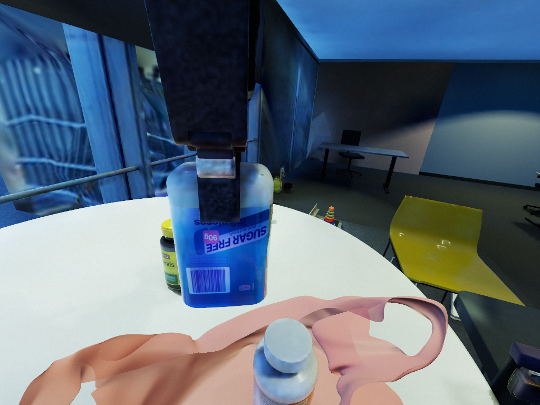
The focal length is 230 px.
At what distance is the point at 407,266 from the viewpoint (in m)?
1.006

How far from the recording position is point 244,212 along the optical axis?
0.419 feet

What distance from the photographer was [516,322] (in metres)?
0.347

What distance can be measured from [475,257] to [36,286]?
1615 millimetres

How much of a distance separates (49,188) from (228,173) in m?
1.453

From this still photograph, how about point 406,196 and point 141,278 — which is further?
point 406,196

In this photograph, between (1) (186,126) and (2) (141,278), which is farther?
(2) (141,278)

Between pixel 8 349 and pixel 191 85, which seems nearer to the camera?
pixel 191 85

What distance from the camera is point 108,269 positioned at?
0.399 m

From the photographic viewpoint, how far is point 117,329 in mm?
292

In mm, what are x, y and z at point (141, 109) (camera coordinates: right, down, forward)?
(-809, -584, 1417)

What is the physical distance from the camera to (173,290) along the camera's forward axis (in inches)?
14.14

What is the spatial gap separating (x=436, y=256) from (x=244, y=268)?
133.4cm

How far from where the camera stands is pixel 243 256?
0.139 meters

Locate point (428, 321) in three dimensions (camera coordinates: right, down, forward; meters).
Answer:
(0.231, 0.173, 0.328)

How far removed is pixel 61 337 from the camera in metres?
0.279

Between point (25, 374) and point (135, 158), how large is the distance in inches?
59.69

